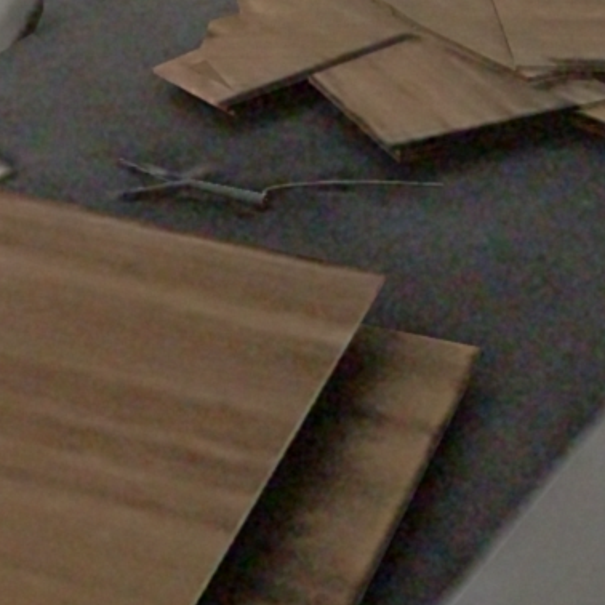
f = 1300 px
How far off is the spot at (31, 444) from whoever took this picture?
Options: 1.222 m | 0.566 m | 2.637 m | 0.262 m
0.262 m
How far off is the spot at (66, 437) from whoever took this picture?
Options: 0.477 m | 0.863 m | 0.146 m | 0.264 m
0.264 m
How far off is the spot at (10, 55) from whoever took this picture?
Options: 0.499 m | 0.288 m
0.499 m
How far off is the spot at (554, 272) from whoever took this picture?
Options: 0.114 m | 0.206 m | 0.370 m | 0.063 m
0.370 m
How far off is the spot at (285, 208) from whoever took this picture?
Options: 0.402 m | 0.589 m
0.402 m
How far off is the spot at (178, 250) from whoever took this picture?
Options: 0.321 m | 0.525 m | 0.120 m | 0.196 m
0.321 m
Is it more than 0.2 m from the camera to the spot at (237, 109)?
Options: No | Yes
Yes
